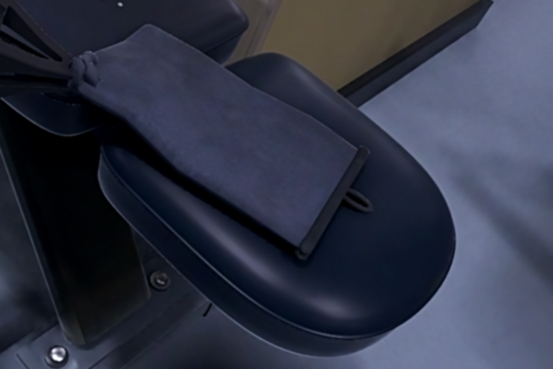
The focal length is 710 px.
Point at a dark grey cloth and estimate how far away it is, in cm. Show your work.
Location: (262, 141)
Opposite edges: (111, 46), (337, 207)
Size in pixels = √((337 - 111)² + (207 - 46)²) = 277 px
Physical size ≈ 19.5 cm
Depth = focal length × physical size / size in pixels = 710 × 19.5 / 277 = 50.0 cm
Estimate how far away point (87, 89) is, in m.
0.472
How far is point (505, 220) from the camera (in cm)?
122.8
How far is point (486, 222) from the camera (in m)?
1.211
